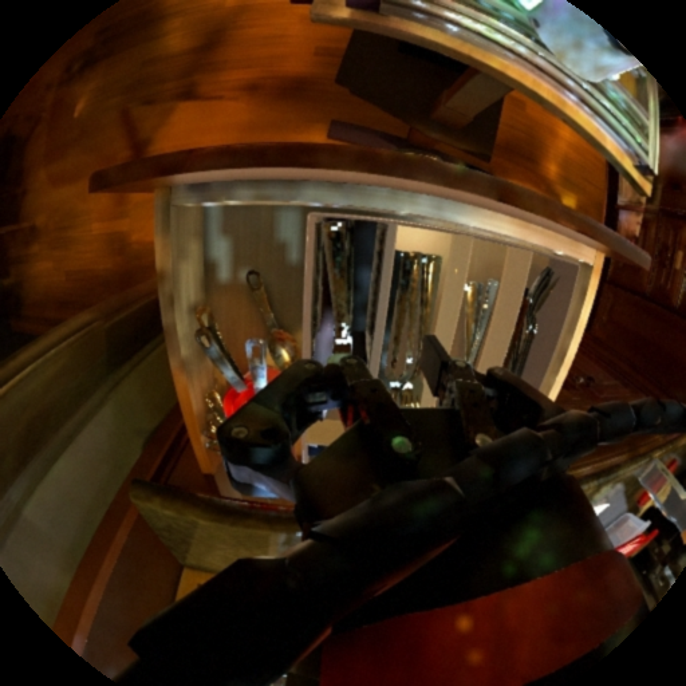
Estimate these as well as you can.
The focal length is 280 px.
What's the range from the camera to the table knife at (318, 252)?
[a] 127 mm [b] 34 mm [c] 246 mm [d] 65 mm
[c]
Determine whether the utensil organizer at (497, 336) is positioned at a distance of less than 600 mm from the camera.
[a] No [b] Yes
[b]
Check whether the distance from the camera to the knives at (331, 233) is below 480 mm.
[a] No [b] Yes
[b]
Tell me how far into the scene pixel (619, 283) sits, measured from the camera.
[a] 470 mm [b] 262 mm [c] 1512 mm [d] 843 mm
[d]
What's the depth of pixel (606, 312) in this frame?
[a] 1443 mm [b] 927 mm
[b]
